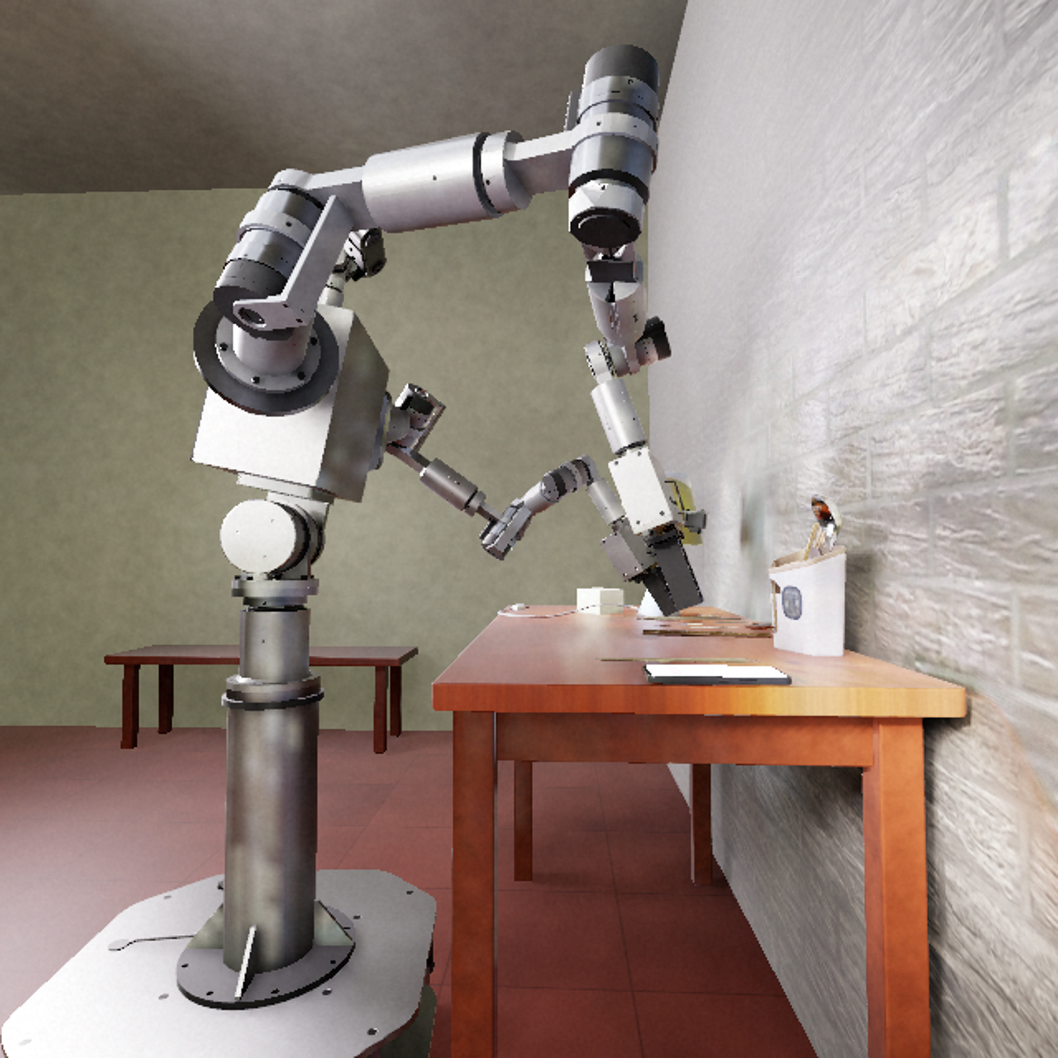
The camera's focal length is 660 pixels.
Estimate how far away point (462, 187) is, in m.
0.545
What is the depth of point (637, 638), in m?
1.148
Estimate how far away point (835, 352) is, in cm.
110.5
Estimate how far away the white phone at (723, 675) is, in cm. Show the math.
Real size: about 16.3 cm
Endpoints: (643, 674), (791, 676)
Apparent size = sqrt((791 - 643)^2 + (676 - 674)^2) = 148 px
Depth = focal length * real size / apparent size = 660 * 16.3 / 148 = 72.7 cm
